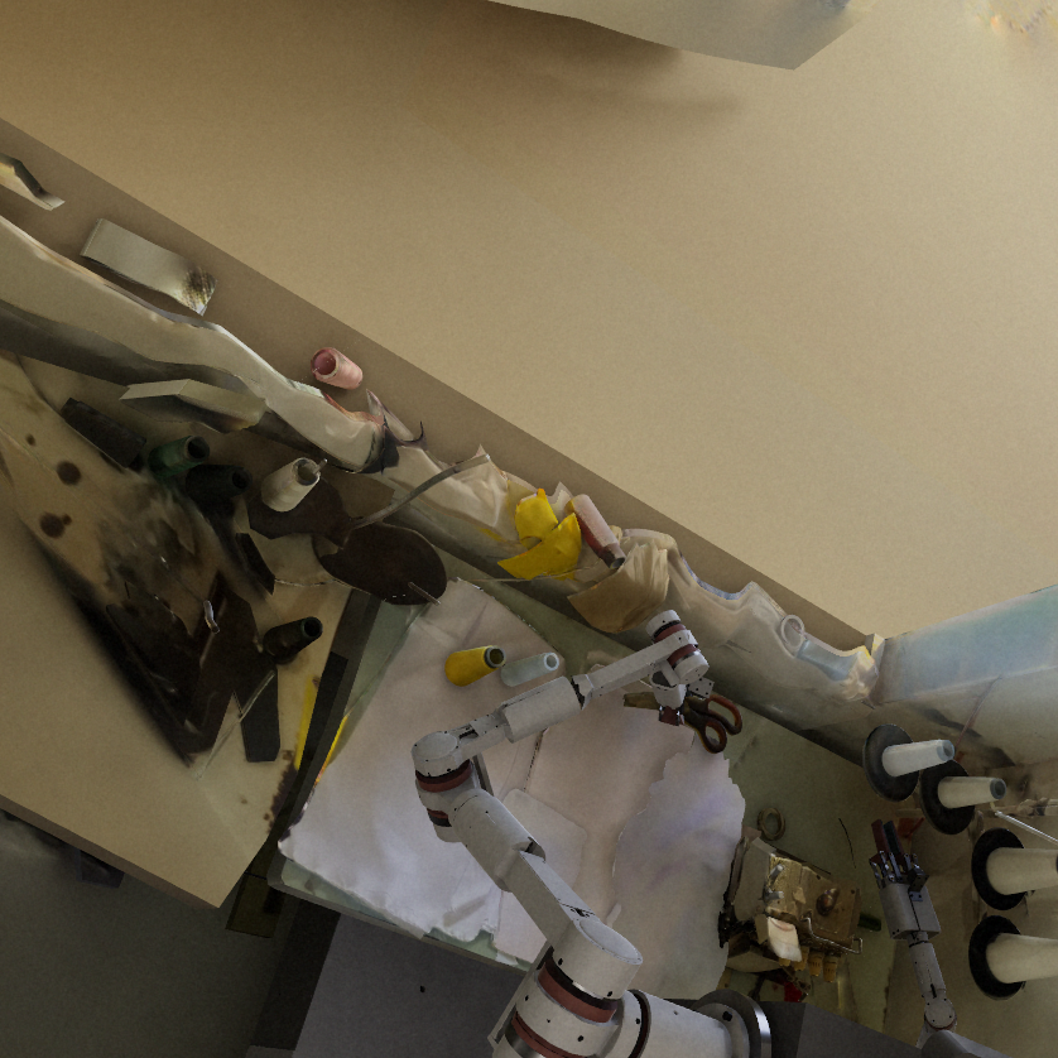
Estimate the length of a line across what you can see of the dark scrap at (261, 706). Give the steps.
Actual size ≈ 15.8 cm
Opposite edges: (247, 647), (275, 761)
Apparent size = √((275 - 247)² + (761 - 647)²) = 117 px
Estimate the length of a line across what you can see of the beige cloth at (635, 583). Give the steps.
Actual size ≈ 15.9 cm
Opposite edges: (588, 622), (666, 560)
Apparent size = √((666 - 588)² + (622 - 560)²) = 100 px
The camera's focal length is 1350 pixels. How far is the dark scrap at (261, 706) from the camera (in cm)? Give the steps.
Depth = focal length × actual size / apparent size = 1350 × 15.8 / 117 = 182.3 cm
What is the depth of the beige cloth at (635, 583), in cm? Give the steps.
Depth = focal length × actual size / apparent size = 1350 × 15.9 / 100 = 214.7 cm
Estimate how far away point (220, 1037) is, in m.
2.450
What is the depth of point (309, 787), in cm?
189.1
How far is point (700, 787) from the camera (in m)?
2.117
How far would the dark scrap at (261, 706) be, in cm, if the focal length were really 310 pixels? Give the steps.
Depth = focal length × actual size / apparent size = 310 × 15.8 / 117 = 41.9 cm
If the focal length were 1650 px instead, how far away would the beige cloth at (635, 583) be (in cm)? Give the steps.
Depth = focal length × actual size / apparent size = 1650 × 15.9 / 100 = 262.4 cm
